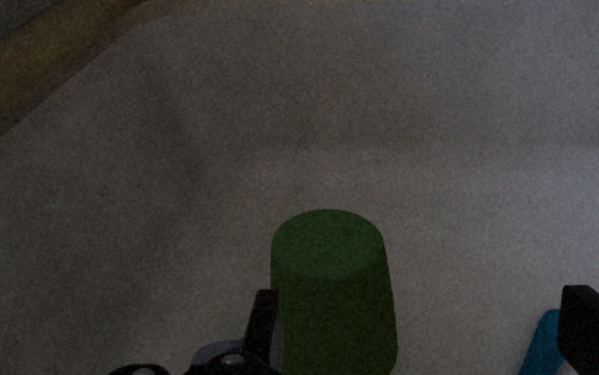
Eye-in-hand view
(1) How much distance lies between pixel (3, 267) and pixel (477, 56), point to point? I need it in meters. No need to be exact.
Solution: 0.37 m
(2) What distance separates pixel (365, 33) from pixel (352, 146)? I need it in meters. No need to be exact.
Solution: 0.10 m
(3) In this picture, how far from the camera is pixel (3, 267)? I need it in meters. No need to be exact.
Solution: 0.26 m
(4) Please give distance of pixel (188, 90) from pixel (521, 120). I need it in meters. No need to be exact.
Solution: 0.28 m
